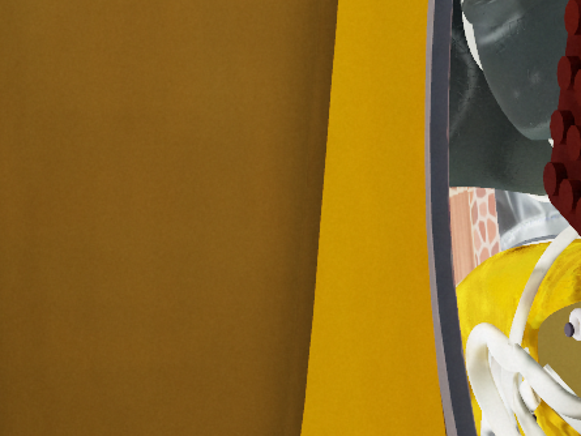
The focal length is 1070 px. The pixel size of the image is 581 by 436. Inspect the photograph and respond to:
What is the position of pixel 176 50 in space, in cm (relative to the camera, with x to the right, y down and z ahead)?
(-1.0, -1.4, 9.0)

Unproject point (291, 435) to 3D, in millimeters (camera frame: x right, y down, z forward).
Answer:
(0, 13, 69)

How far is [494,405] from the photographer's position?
0.392 m

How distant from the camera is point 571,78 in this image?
0.317 ft

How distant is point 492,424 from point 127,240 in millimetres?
321

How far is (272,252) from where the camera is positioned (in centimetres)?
9.0

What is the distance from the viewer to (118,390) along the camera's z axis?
8.7 centimetres

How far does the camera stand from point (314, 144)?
0.071m

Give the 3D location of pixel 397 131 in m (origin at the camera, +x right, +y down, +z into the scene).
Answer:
(0.007, -0.006, 0.073)

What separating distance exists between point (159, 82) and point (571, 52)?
0.037m

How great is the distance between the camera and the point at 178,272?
8.9 centimetres

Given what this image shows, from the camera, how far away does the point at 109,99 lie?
0.089m

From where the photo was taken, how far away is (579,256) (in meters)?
0.361

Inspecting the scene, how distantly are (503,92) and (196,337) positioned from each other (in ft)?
0.752

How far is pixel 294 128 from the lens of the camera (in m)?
0.091

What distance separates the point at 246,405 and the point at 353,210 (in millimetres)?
26
